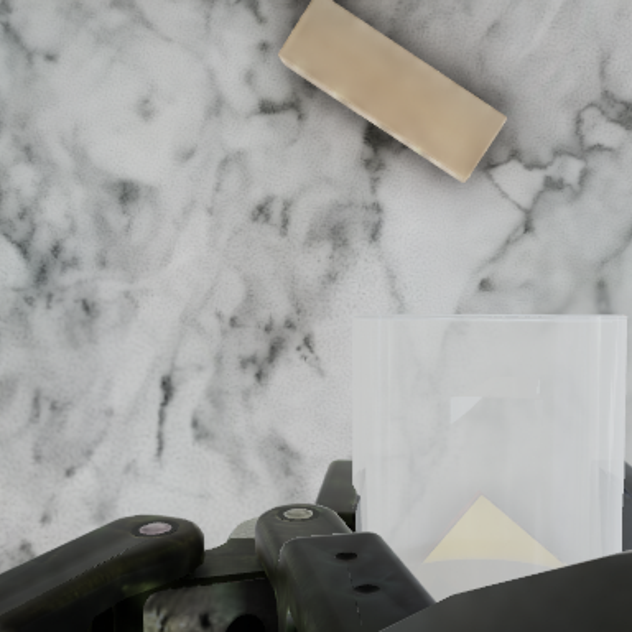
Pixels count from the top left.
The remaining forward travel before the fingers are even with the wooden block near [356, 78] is 12.8cm.
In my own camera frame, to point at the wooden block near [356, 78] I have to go up.
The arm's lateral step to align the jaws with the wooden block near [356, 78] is 2.9cm left.
